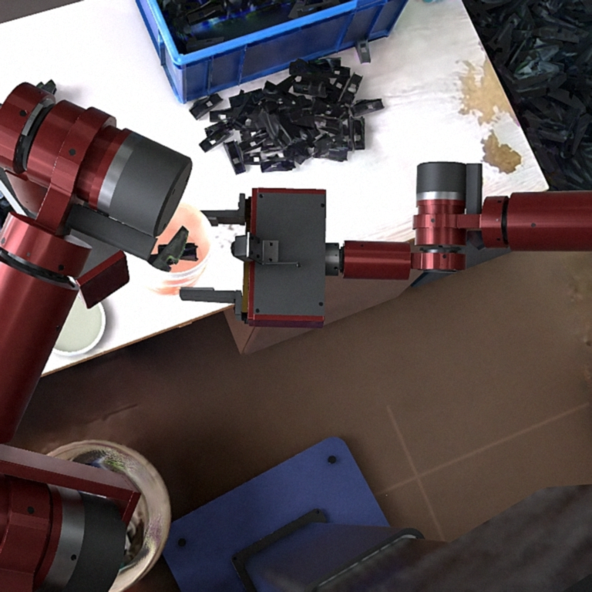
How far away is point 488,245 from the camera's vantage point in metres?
1.01

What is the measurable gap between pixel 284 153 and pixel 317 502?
872 mm

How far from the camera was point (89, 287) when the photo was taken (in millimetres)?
735

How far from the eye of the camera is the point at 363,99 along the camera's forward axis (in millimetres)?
1263

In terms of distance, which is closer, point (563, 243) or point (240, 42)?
point (563, 243)

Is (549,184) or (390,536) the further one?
(549,184)

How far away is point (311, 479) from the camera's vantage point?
6.118 ft

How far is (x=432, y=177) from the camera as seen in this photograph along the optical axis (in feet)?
3.33

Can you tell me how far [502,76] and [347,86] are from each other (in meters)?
0.26

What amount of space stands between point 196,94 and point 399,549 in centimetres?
63.6

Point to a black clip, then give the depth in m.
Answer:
(315, 89), 1.230 m

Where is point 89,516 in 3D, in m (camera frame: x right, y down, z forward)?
(-0.146, 0.156, 0.658)

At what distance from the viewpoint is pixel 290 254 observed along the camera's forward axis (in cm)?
101.6

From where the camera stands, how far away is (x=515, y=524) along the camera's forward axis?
0.77 meters

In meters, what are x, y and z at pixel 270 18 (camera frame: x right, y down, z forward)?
(-0.032, -0.359, 1.202)

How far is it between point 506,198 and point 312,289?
230 millimetres

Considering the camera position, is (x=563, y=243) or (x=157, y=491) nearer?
(x=563, y=243)

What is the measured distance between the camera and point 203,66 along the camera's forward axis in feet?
3.83
